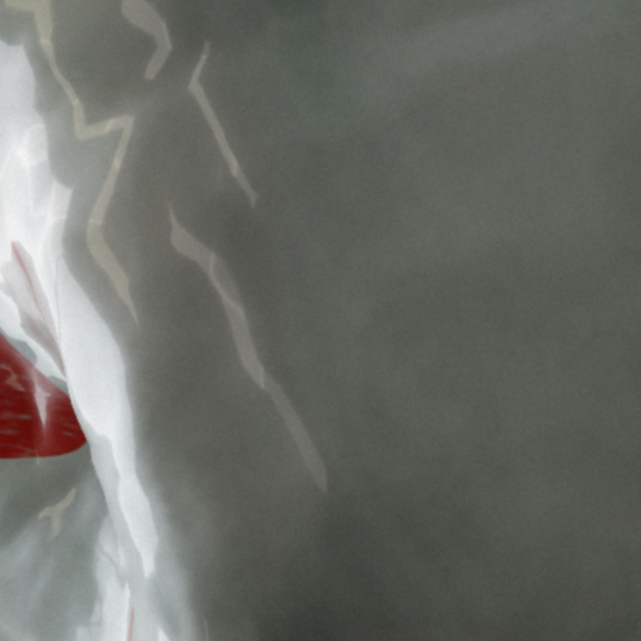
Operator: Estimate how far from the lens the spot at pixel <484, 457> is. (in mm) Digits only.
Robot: 78
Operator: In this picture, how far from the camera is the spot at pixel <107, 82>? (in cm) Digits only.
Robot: 7.2
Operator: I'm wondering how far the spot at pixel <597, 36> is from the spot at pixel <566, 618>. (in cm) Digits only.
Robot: 6.3
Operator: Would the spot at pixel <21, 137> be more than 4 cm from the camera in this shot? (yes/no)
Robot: Yes.
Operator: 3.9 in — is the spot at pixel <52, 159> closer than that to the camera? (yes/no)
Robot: Yes.
